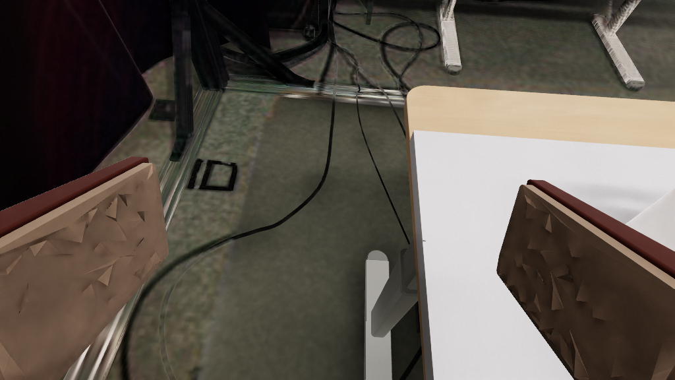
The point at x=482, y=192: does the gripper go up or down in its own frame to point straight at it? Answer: For pointing at the point at x=482, y=192, the required vertical shift in gripper coordinates is down.
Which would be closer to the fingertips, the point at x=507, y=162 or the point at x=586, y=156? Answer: The point at x=507, y=162 is nearest.
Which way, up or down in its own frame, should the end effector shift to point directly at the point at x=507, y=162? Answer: To aim directly at the point at x=507, y=162, the end effector must shift, in its own frame, down.
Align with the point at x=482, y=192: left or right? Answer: That's right.
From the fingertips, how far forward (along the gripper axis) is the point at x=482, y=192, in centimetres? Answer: 21.5 centimeters along the approach axis.
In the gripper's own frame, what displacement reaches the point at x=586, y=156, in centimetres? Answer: It's 24.9 centimeters to the right, 5.7 centimeters down and 25.7 centimeters forward in the gripper's frame.
